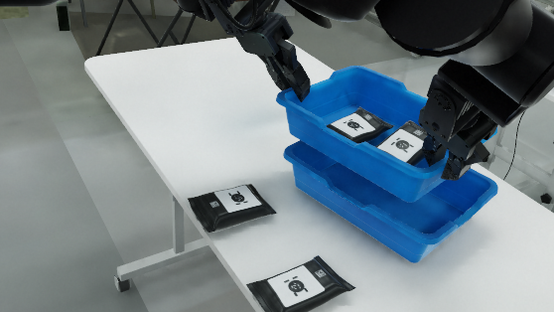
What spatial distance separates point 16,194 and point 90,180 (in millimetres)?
275

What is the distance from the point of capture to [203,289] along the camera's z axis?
175.0 cm

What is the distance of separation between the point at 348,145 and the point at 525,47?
0.43m

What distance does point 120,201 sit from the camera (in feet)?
6.86

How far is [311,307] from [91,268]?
1251mm

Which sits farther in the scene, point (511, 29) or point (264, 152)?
point (264, 152)

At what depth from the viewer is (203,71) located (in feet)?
4.57

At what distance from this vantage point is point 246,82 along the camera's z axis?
4.441ft

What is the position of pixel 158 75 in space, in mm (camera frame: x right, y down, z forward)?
(-301, -205, 1350)

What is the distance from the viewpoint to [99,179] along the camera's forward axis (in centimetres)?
219.7

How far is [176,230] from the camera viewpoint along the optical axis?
170.1cm

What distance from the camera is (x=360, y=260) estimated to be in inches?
33.33

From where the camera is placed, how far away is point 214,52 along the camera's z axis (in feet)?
4.93

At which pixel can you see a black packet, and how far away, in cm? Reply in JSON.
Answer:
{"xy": [320, 282], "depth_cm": 76.3}

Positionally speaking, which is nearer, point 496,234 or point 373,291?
point 373,291

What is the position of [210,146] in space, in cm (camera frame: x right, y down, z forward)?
(-13.5, -1.9, 109.1)

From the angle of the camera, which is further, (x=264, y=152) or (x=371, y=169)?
(x=264, y=152)

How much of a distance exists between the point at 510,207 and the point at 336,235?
359 millimetres
